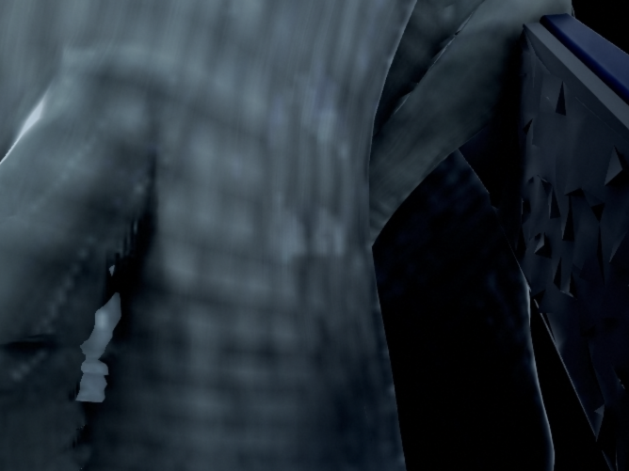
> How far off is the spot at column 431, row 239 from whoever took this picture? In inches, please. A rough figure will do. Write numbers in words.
Four inches.
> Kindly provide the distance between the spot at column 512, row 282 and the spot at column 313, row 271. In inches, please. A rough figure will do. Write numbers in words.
Three inches.
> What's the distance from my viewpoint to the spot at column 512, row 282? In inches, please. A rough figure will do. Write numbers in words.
Four inches.
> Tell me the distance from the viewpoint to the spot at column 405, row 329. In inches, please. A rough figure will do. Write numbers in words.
Four inches.
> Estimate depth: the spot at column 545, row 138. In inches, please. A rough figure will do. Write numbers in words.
Three inches.
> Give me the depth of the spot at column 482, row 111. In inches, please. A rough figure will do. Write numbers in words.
Three inches.
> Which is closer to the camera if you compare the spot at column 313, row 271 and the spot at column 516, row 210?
The spot at column 313, row 271.
